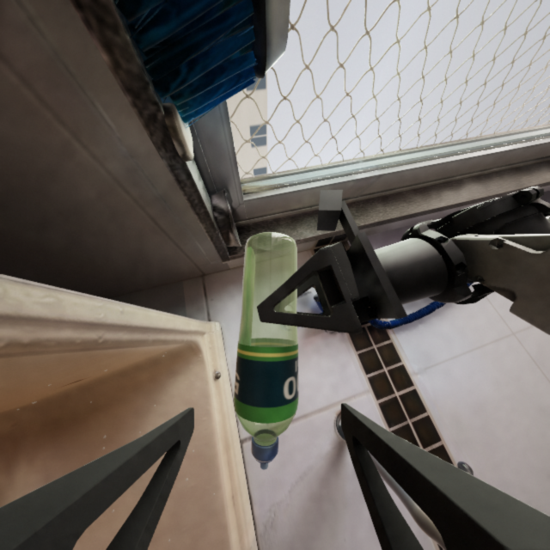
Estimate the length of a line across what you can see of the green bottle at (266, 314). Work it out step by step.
Actual span ≈ 18.5 cm
Edge pixels: (266, 232), (266, 446)
Span in pixels = 446 - 232 = 214 px
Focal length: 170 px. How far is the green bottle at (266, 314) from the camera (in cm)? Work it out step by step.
Depth = focal length × actual span / span in pixels = 170 × 18.5 / 214 = 14.7 cm
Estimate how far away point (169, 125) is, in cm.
13.1
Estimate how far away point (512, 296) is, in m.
0.12
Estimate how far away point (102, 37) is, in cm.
9.3
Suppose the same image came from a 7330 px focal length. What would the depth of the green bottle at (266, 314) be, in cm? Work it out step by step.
Depth = focal length × actual span / span in pixels = 7330 × 18.5 / 214 = 633.7 cm
